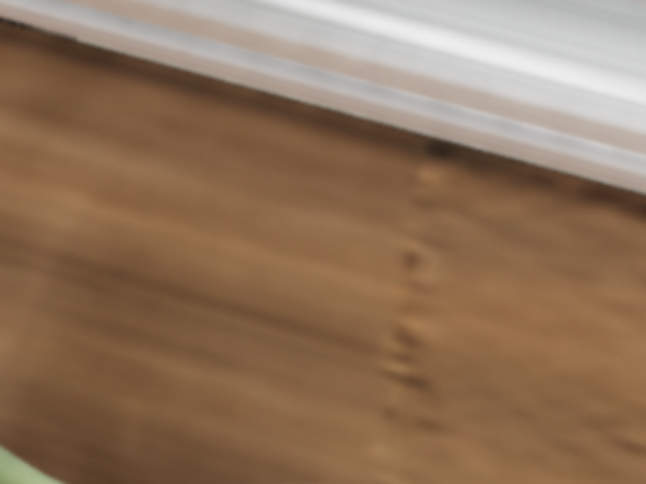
Depth estimate for pixel (206, 380), please. Answer in centimetres. Digits only.
21.1
Give me the depth of pixel (1, 95). Answer in centimetres. Digits only.
22.0
Please compute the straight-line distance between pixel (454, 185) and pixel (243, 386). Answer in centimetres. Digits only.
2.6
Q: distance between pixel (431, 302) and pixel (206, 380) in centimetres? Digits only.
2.1
Estimate the distance that separates pixel (27, 62) and pixel (95, 128). Answer in centimetres. Digits only.
0.9
